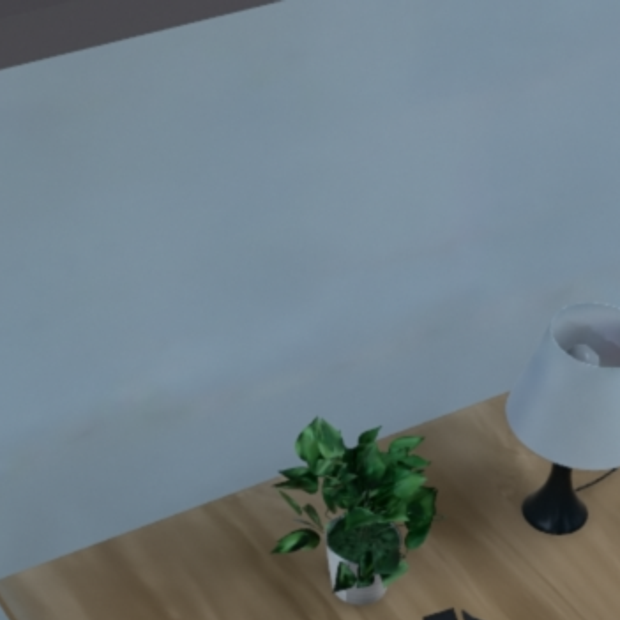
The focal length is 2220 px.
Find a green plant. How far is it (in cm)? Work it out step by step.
Pixel: (393, 490)
Opposite edges: (326, 422), (407, 566)
Size in pixels = √((407 - 326)² + (566 - 422)²) = 165 px
Real size ≈ 23.3 cm
Distance = focal length · real size / size in pixels = 2220 · 23.3 / 165 = 313.5 cm
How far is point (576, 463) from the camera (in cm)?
310.5
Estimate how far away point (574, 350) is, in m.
3.116
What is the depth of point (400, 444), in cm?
310.5
